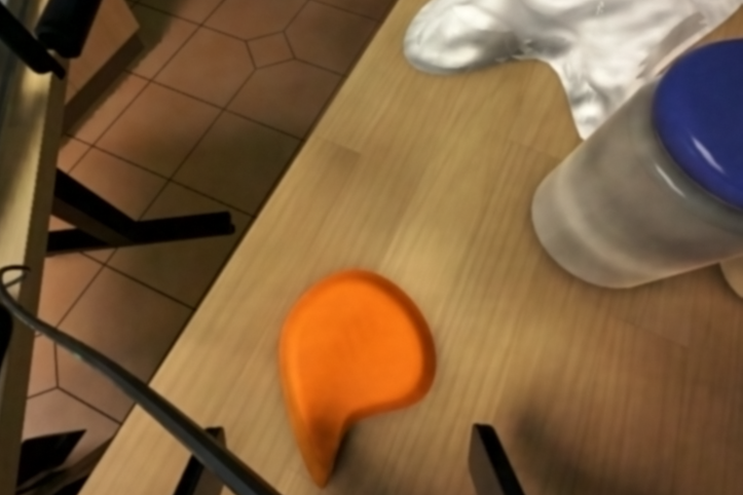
What tool-frame translation puts the tip on the spot at pixel <729, 178> in cm? Digits only. Use signs: + is right and down and forward. [12.2, -9.3, 0.5]
If I wanted my jaws lined up with the spot at pixel <691, 86>, how far would I slide sideways in cm? Digits only. Count right as positive. 11.8
What's the horizontal offset of the spot at pixel <606, 143> from the tool tip in this view in cm? Digits only. Positive means right. 11.1
How far in front of the tool tip does the spot at pixel <691, 86> sit along the approach axis, ignoring sideways offset in cm? Digits only. 2.4
How much further along its pointing direction must the tool tip go to reach the level of the spot at pixel <606, 143> in cm? Digits only. 4.8
how far up or down should you move the gripper, in its own frame, to line up on the spot at pixel <691, 86> in cm? Digits only. Positive means down. -12.1
